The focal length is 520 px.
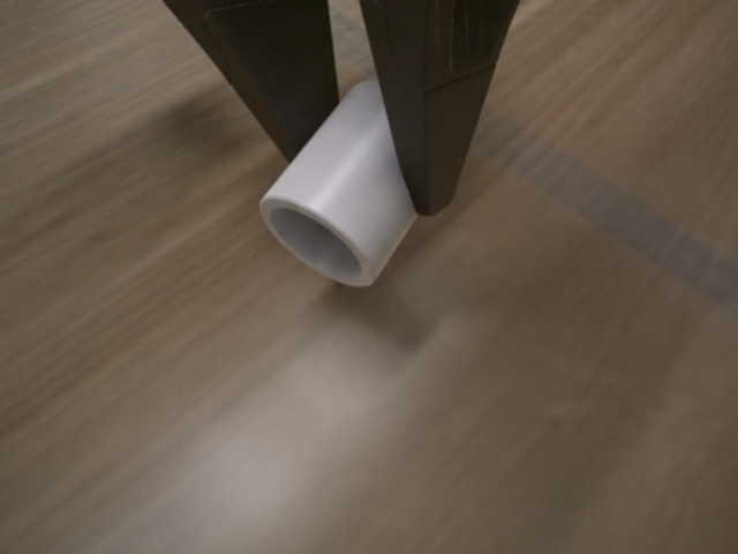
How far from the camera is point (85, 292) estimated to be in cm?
16.7

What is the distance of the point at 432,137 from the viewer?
109 mm

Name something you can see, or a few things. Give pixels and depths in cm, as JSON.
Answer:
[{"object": "short white hollow cylinder", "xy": [326, 221], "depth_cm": 11.3}]

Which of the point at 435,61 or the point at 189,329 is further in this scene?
the point at 189,329

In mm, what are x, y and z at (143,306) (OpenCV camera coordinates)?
(-71, 9, 165)

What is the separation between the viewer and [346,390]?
0.154 metres

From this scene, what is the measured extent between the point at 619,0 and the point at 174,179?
0.788 feet

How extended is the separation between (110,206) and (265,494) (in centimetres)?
11.4

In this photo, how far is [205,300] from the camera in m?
0.167

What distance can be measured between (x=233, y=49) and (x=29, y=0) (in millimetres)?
193

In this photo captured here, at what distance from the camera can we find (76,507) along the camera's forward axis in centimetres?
13.4

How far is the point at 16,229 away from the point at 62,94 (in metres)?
0.068

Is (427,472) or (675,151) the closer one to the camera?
(427,472)

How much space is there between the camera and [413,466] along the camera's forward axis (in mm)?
144

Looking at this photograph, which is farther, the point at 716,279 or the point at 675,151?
the point at 675,151

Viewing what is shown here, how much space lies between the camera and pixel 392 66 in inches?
3.84

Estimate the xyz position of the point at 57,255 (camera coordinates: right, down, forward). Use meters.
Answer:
(-0.103, -0.007, 0.173)

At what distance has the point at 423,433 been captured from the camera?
149 mm
